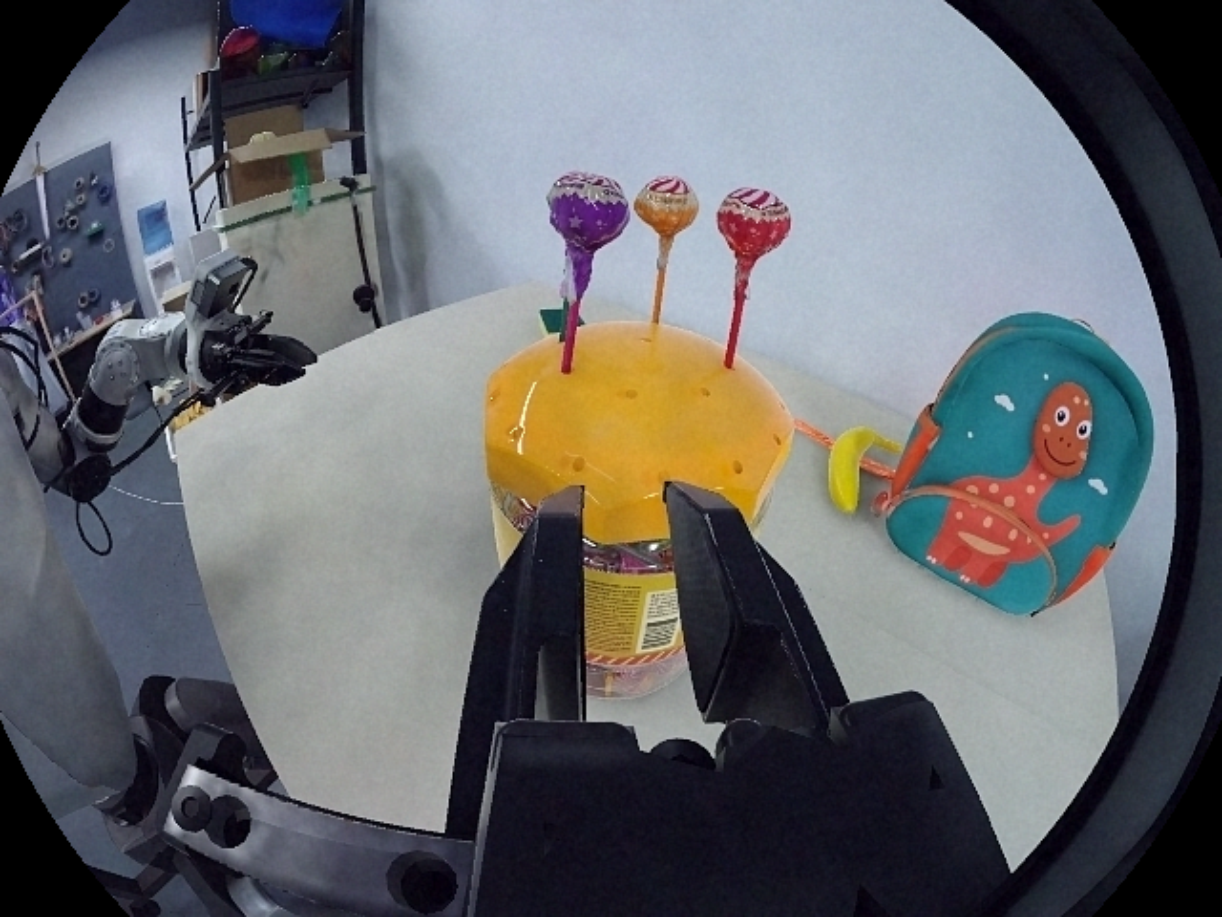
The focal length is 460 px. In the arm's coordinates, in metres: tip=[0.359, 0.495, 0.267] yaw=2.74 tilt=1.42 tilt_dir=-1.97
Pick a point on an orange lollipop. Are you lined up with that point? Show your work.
Orange lollipop: pixel (667, 197)
Spot straight below the gripper: (598, 755)
Error right in the image ≈ 0.022 m
Error up in the image ≈ 0.121 m
Image right, in the arm's axes = (cos(yaw), sin(yaw)) = (cos(2.74), sin(2.74)) = (-0.920, 0.391)
Image up, in the arm's axes = (-sin(yaw), cos(yaw)) = (-0.391, -0.920)
Move = error right × image right + error up × image up = 0.022 × (-0.920, 0.391) + 0.121 × (-0.391, -0.920) = (-0.068, -0.103) m
Target = tip + move = (0.359, 0.495) + (-0.068, -0.103) = (0.291, 0.392) m
Length of the move = √((-0.068)² + (-0.103)²) = 0.123 m
Lined up (within 0.02 m)? 0.123 ≥ 0.02, so no
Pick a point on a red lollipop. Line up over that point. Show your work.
Red lollipop: pixel (739, 226)
Spot straight below the gripper: (598, 755)
Error right in the image ≈ 0.044 m
Error up in the image ≈ 0.088 m
Image right, in the arm's axes = (cos(yaw), sin(yaw)) = (cos(2.74), sin(2.74)) = (-0.920, 0.391)
Image up, in the arm's axes = (-sin(yaw), cos(yaw)) = (-0.391, -0.920)
Move = error right × image right + error up × image up = 0.044 × (-0.920, 0.391) + 0.088 × (-0.391, -0.920) = (-0.075, -0.064) m
Target = tip + move = (0.359, 0.495) + (-0.075, -0.064) = (0.284, 0.431) m
Length of the move = √((-0.075)² + (-0.064)²) = 0.099 m
Lined up before moving (within 0.02 m)? 0.099 ≥ 0.02, so no
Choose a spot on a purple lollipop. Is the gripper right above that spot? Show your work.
Purple lollipop: pixel (592, 224)
Spot straight below the gripper: (598, 755)
Error right in the image ≈ -0.009 m
Error up in the image ≈ 0.075 m
Image right, in the arm's axes = (cos(yaw), sin(yaw)) = (cos(2.74), sin(2.74)) = (-0.920, 0.391)
Image up, in the arm's axes = (-sin(yaw), cos(yaw)) = (-0.391, -0.920)
Move = error right × image right + error up × image up = -0.009 × (-0.920, 0.391) + 0.075 × (-0.391, -0.920) = (-0.021, -0.073) m
Target = tip + move = (0.359, 0.495) + (-0.021, -0.073) = (0.338, 0.422) m
Length of the move = √((-0.021)² + (-0.073)²) = 0.076 m
Lined up (within 0.02 m)? 0.076 ≥ 0.02, so no
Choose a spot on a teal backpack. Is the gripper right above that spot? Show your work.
Teal backpack: pixel (1014, 532)
Spot straight below the gripper: (598, 755)
Error right in the image ≈ 0.379 m
Error up in the image ≈ 0.100 m
Image right, in the arm's axes = (cos(yaw), sin(yaw)) = (cos(2.74), sin(2.74)) = (-0.920, 0.391)
Image up, in the arm's axes = (-sin(yaw), cos(yaw)) = (-0.391, -0.920)
Move = error right × image right + error up × image up = 0.379 × (-0.920, 0.391) + 0.100 × (-0.391, -0.920) = (-0.388, 0.056) m
Target = tip + move = (0.359, 0.495) + (-0.388, 0.056) = (-0.029, 0.551) m
Length of the move = √((-0.388)² + 0.056²) = 0.392 m
Lined up (within 0.02 m)? 0.392 ≥ 0.02, so no
